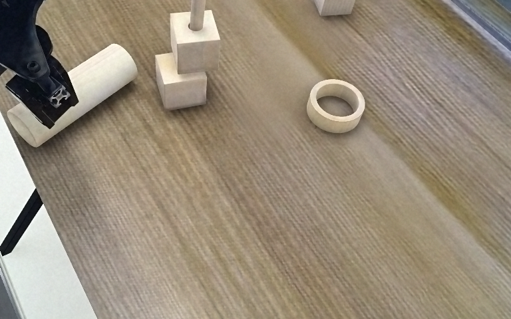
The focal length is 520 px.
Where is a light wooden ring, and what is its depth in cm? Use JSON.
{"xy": [321, 117], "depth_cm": 37.8}
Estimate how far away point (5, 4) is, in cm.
23.0
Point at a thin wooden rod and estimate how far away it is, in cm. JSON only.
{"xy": [195, 11], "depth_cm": 33.4}
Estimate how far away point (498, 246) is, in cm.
34.7
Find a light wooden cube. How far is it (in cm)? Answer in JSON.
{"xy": [170, 92], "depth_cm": 36.4}
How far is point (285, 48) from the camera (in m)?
0.433
